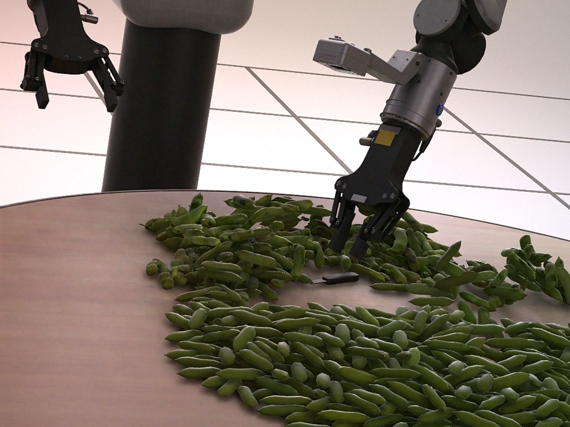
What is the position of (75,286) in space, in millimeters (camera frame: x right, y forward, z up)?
(-206, 1901, -72)

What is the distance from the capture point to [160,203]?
2.21 m

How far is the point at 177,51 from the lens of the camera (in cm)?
253.2

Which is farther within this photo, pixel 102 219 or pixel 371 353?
pixel 102 219

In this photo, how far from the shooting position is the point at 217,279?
1.93 m

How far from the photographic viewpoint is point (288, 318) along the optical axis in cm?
181.6

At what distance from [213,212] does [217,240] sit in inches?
11.68

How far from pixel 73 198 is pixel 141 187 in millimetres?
413

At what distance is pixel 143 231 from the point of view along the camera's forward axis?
2104 millimetres

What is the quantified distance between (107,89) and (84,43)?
0.196 feet

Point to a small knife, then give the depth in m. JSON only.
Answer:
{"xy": [335, 279], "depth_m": 2.033}

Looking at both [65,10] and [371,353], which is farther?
[65,10]

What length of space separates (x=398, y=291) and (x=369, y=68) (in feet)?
0.80

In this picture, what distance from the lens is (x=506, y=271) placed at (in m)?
2.03

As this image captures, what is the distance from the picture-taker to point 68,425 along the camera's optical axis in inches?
62.17

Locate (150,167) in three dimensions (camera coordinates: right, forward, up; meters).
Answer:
(-0.180, 2.578, 0.061)

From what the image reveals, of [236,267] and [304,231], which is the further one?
[304,231]

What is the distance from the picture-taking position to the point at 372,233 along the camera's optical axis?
2018mm
